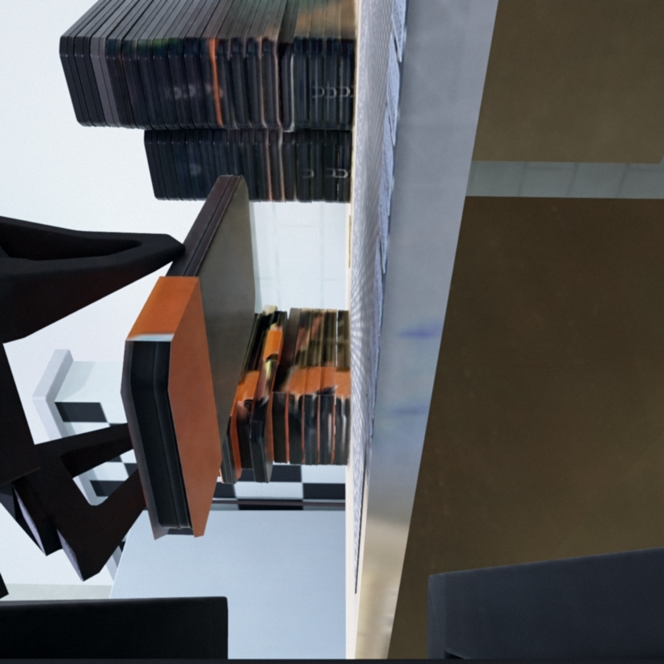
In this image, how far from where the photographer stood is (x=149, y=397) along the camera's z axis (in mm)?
192

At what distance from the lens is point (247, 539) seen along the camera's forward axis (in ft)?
4.448

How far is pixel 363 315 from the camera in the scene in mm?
318

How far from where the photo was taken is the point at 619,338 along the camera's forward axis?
0.768m

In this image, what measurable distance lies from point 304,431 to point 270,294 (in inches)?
26.02

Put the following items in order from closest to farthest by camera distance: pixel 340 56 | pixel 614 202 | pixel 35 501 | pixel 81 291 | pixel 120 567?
pixel 81 291
pixel 35 501
pixel 340 56
pixel 614 202
pixel 120 567

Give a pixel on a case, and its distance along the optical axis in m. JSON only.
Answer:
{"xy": [169, 103], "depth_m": 0.607}

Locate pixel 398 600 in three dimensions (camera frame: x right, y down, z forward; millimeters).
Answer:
(62, 252, 597)

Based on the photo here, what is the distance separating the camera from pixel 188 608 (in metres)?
0.075

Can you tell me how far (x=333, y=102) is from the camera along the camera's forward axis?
60.3 cm

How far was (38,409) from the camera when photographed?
1.225 meters

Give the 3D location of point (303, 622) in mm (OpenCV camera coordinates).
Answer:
(-54, 558, 1221)

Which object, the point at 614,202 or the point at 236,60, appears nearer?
the point at 236,60

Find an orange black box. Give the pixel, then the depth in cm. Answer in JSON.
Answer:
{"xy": [197, 416], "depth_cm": 22.3}

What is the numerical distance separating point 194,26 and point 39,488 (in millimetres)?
494

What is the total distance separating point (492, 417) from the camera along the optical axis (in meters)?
0.706

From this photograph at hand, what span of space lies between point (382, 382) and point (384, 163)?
81mm

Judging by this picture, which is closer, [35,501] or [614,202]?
[35,501]

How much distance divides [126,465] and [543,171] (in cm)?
102.4
